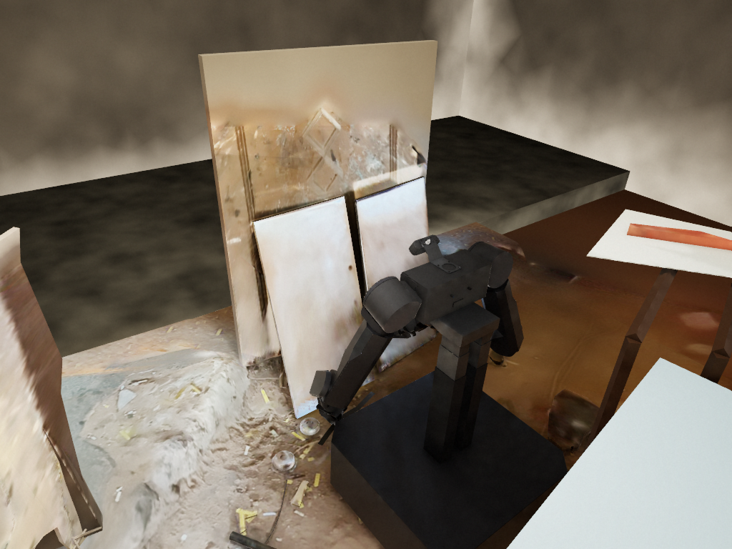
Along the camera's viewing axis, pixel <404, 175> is 2.32 m out.
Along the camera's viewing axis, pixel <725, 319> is 1.40 m out.
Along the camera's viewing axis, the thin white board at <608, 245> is 1.68 m out.
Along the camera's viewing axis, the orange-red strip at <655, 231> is 1.72 m out.
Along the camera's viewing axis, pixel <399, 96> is 2.12 m out.
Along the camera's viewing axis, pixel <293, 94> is 1.84 m out.
